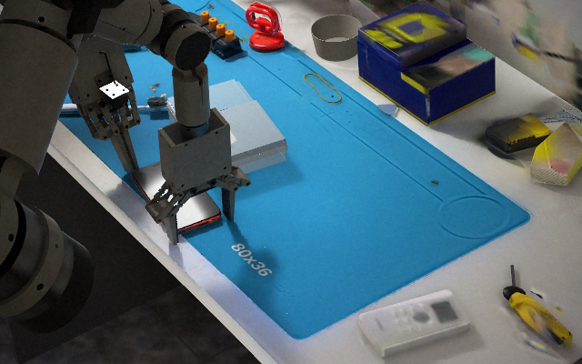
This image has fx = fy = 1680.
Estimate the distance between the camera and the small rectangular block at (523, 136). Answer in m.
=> 2.29 m
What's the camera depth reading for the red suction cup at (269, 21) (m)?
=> 2.52 m
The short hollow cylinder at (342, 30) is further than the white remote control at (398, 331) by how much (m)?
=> 0.54 m
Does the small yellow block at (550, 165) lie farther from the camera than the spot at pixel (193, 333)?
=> no
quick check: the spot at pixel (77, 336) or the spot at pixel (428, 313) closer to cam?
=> the spot at pixel (428, 313)
